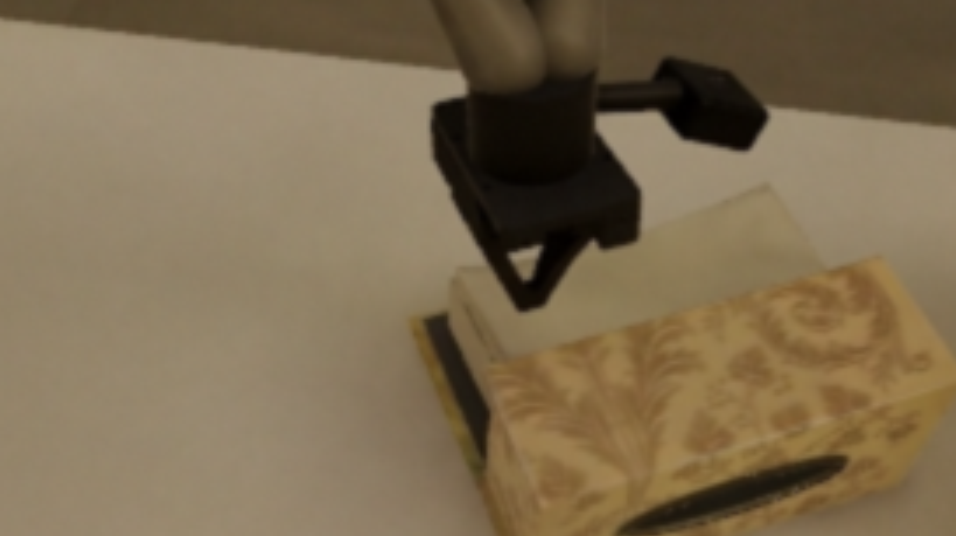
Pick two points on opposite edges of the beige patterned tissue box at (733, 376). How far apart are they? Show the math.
Real span ≈ 26.5 cm
Endpoints: (465, 460), (923, 317)
Span in the image = √((923 - 465)² + (460 - 317)²) = 480 px
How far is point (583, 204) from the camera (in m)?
0.55
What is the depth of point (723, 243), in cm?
76.1
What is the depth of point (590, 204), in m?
0.55
